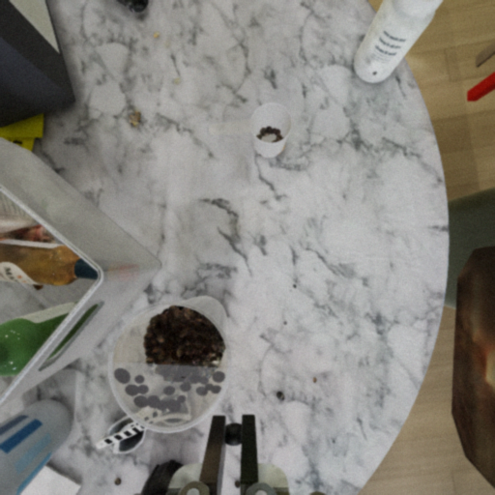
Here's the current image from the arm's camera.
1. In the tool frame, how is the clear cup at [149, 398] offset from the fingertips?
Left by 70 millimetres, down by 17 millimetres and forward by 56 millimetres
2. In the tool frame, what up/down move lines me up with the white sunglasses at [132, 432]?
Down by 123 millimetres
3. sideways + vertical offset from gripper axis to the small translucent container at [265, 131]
Right by 30 millimetres and up by 253 millimetres
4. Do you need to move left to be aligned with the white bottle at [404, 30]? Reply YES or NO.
NO
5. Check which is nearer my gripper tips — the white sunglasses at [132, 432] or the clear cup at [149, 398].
The clear cup
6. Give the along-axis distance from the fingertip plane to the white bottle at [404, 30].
104 millimetres
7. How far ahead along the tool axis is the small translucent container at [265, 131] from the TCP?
174 millimetres
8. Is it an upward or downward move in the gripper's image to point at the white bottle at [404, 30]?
Up
